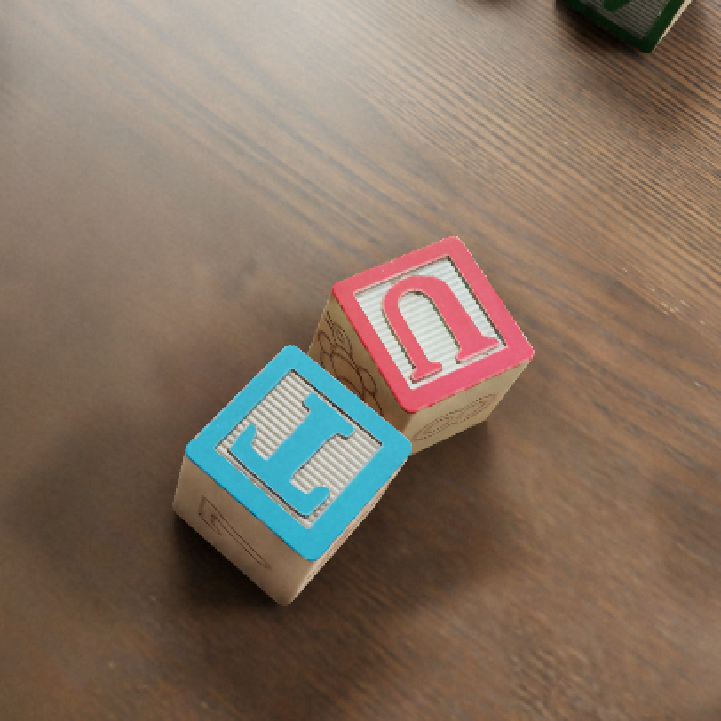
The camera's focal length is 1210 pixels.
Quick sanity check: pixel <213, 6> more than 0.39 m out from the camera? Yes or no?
no
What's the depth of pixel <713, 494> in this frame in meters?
0.262 m
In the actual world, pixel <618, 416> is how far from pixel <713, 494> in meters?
0.025 m
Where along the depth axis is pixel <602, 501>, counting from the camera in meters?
0.255 m
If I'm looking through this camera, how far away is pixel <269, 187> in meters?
0.272 m
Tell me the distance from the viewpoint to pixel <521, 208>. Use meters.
0.284 m
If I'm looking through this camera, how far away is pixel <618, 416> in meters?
0.265 m
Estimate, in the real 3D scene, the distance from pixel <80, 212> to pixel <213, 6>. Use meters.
0.068 m
